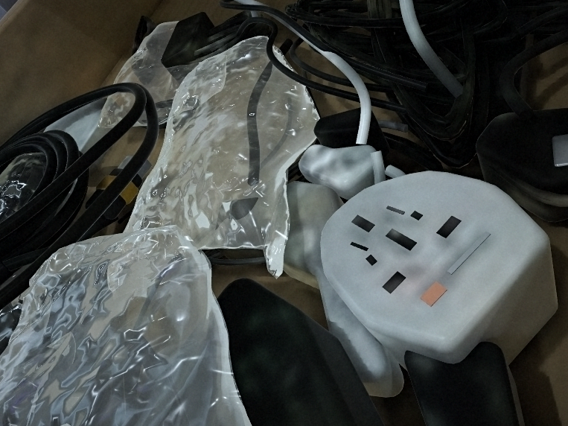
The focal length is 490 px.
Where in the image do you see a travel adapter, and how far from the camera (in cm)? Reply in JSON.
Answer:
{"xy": [417, 244], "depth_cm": 14.4}

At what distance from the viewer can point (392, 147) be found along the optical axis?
20.6 cm

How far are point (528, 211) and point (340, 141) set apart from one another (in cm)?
7.7

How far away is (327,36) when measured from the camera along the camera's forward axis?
23.8 centimetres

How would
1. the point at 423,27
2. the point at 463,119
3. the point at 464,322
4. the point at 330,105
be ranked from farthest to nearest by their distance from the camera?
the point at 330,105, the point at 423,27, the point at 463,119, the point at 464,322

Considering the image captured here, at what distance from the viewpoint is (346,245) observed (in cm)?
15.6

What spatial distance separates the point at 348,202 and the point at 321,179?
3.3cm

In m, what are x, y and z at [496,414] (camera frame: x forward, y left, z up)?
(0.121, -0.052, -0.049)

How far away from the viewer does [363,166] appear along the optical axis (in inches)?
7.41

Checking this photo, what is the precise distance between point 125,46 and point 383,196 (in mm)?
353

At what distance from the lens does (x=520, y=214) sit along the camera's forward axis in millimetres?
134

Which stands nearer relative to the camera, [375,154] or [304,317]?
[304,317]

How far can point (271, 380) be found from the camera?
132 millimetres

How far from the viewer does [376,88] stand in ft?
0.681

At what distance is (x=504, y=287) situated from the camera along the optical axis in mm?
126

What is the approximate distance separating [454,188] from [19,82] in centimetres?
34.3

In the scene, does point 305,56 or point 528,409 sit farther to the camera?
point 305,56

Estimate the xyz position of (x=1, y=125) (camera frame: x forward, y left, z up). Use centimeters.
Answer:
(36.2, 20.7, 6.4)
